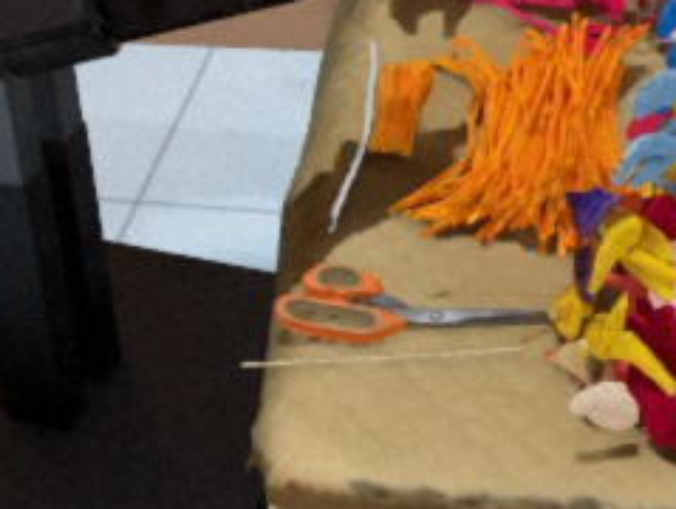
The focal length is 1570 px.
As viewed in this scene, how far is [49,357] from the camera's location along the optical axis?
5.979ft

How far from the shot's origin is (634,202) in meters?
1.19

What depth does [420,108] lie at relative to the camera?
1.47m

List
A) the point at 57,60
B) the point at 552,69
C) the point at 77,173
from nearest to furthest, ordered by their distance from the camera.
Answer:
the point at 57,60 < the point at 552,69 < the point at 77,173

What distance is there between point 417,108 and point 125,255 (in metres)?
0.82

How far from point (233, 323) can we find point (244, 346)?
0.05 metres

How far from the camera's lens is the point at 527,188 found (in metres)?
1.29

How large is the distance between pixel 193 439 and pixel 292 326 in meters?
0.70

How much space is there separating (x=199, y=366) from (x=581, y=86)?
0.75m

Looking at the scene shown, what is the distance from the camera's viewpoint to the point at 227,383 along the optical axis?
6.398ft

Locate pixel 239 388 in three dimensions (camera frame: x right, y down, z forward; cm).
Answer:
(-12.2, 16.6, 194.1)

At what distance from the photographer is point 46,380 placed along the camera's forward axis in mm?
1847

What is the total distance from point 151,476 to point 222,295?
0.35m

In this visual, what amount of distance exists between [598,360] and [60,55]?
1.469 feet

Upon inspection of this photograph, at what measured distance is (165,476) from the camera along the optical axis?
5.970 ft

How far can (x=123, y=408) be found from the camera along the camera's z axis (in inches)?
75.53

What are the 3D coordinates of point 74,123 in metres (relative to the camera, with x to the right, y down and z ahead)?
(-0.296, -0.148, 1.770)

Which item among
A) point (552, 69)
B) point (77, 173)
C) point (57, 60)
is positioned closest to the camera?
point (57, 60)

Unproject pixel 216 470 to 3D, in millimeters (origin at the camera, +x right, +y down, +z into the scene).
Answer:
(-141, 252, 1824)

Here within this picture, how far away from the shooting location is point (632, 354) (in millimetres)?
1095

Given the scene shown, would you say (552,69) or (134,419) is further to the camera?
(134,419)
